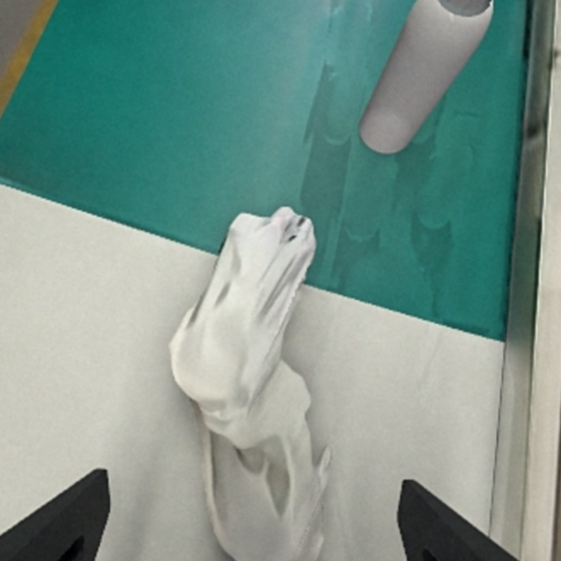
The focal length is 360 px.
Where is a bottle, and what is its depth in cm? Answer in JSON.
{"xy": [433, 66], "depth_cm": 14.5}
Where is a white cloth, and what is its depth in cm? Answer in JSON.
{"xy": [285, 524], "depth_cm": 14.0}
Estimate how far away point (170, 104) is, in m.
0.212
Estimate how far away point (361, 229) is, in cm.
19.5
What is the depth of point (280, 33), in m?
0.226
